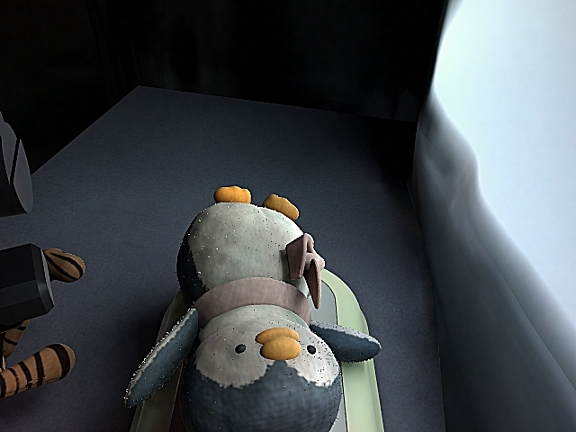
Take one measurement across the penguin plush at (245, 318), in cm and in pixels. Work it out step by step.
Physical size ~ 16.1 cm
Edge pixels: (181, 295), (362, 361)
Size in the image = sqrt((362 - 181)**2 + (361 - 295)**2) = 193 px
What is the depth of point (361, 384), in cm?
39.5
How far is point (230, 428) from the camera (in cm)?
28.2
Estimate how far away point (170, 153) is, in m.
0.779
